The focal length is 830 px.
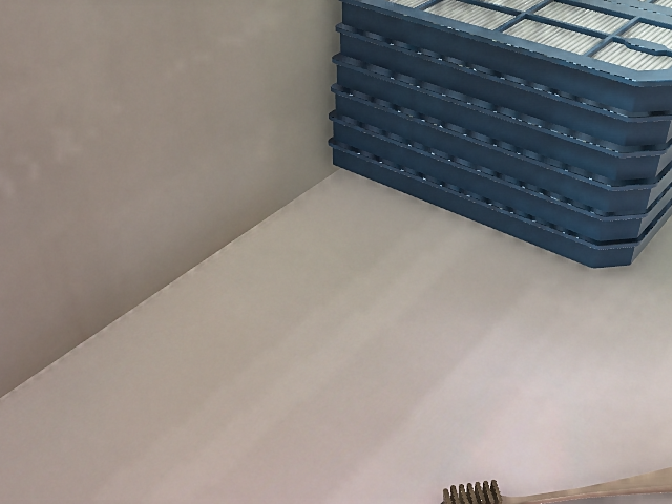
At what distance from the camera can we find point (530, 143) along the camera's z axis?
45.2 centimetres

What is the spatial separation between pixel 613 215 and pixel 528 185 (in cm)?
5.0

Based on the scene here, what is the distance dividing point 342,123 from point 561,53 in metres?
0.154

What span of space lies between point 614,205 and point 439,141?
0.356 ft

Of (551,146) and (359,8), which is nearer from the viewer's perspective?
(551,146)

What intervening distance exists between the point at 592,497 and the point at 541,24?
0.257m

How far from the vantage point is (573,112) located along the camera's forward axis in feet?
1.407

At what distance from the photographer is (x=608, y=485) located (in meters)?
0.341

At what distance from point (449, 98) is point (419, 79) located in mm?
26

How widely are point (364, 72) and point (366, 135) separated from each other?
0.137 feet

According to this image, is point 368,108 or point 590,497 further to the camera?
point 368,108

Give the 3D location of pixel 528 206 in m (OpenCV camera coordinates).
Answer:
(0.109, -0.026, 0.469)

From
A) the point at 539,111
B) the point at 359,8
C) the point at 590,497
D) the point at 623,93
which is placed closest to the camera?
the point at 590,497

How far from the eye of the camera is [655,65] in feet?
1.366

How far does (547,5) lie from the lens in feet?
1.585

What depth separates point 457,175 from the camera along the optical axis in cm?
49.2

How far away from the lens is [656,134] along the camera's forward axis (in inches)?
16.42

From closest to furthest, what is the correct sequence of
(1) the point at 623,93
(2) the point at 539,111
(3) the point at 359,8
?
(1) the point at 623,93
(2) the point at 539,111
(3) the point at 359,8

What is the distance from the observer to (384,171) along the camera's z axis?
52.8 centimetres

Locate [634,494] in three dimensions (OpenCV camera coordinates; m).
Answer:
(0.122, 0.099, 0.341)

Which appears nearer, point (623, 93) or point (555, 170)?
point (623, 93)

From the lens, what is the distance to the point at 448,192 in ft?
1.648

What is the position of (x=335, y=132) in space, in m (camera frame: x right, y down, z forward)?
(0.000, -0.077, 0.541)
